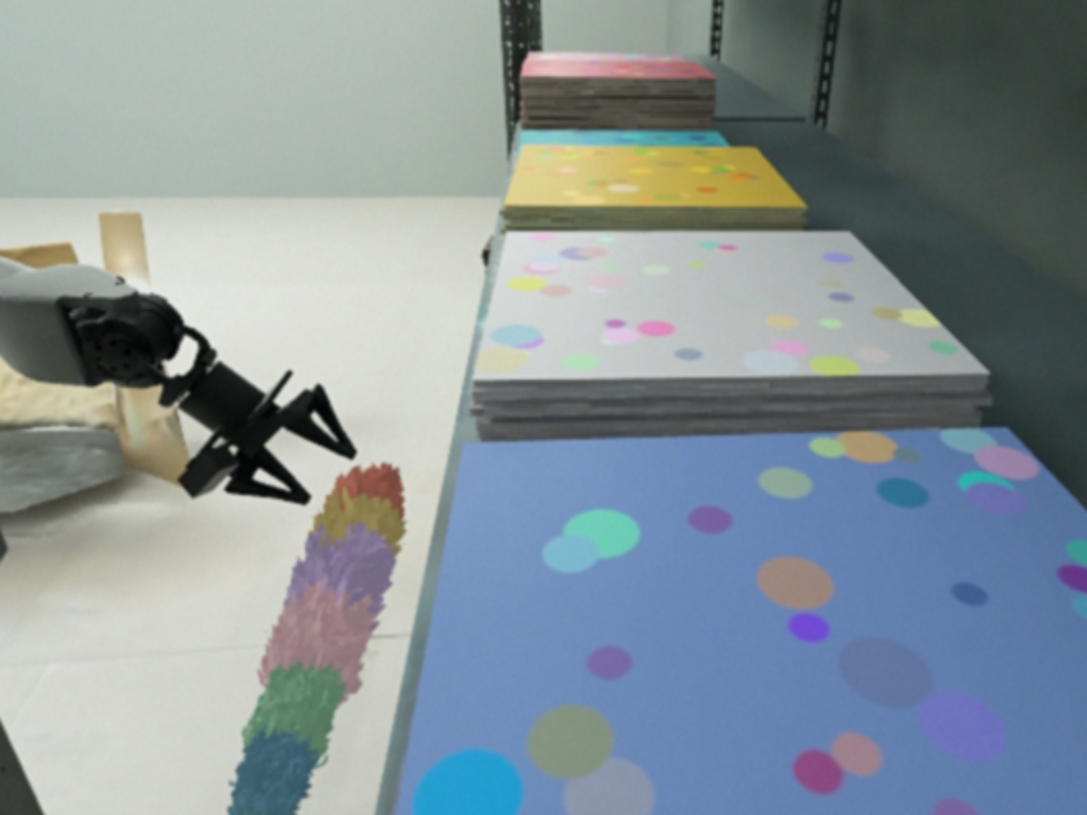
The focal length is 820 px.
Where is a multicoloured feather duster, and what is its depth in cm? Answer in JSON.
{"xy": [281, 743], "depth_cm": 62.3}
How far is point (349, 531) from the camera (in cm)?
79.4
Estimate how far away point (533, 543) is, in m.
0.346
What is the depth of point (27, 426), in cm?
200.9
